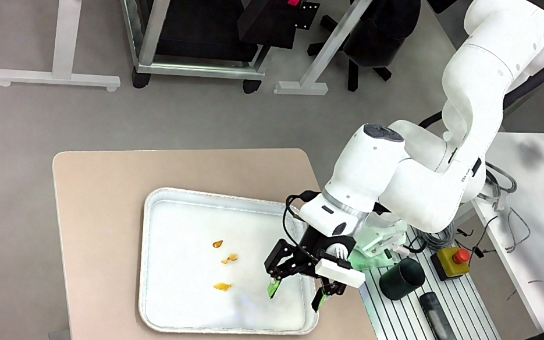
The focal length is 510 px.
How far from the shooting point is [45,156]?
2008mm

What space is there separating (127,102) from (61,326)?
3.355 ft

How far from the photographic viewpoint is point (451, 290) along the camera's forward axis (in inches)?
56.88

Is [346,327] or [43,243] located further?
[43,243]

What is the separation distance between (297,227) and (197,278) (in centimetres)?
26.8

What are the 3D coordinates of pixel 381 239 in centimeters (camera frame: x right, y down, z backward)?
(29.3, 18.5, -135.2)

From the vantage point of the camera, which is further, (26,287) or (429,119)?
(26,287)

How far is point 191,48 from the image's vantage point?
2324mm

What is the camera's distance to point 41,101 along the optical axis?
213.5cm

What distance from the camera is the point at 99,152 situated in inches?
42.37

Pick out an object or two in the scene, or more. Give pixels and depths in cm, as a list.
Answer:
- black elongated box (445, 336): 130.2 cm
- emergency stop button (454, 264): 142.1 cm
- dark green tumbler (393, 280): 130.0 cm

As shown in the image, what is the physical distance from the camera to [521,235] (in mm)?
1535

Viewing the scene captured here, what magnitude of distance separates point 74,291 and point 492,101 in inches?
30.82

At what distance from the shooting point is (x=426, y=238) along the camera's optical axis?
1.488m

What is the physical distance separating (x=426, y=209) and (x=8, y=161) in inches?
66.19

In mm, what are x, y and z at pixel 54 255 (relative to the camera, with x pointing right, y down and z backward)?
(-766, 302, -1812)

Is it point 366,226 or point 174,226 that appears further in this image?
point 366,226

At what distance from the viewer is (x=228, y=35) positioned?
2413 mm
